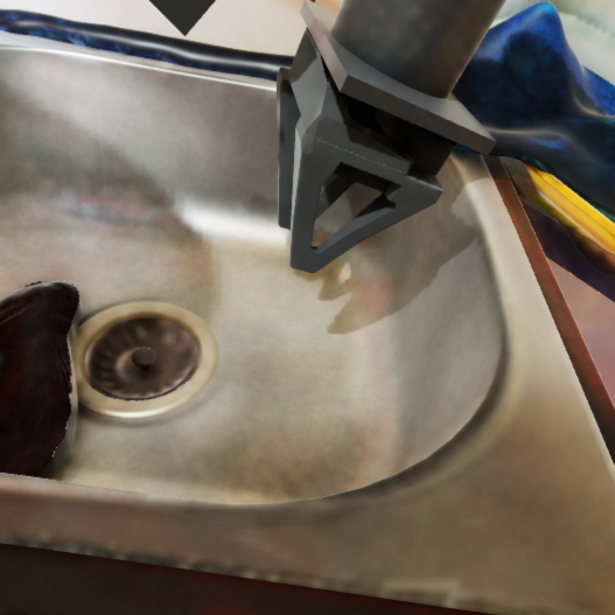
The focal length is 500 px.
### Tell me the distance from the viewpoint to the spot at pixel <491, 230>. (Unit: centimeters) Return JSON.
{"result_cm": 26.1}

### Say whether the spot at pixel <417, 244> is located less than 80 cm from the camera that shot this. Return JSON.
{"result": true}

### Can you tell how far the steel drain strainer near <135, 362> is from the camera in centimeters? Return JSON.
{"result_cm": 33.9}

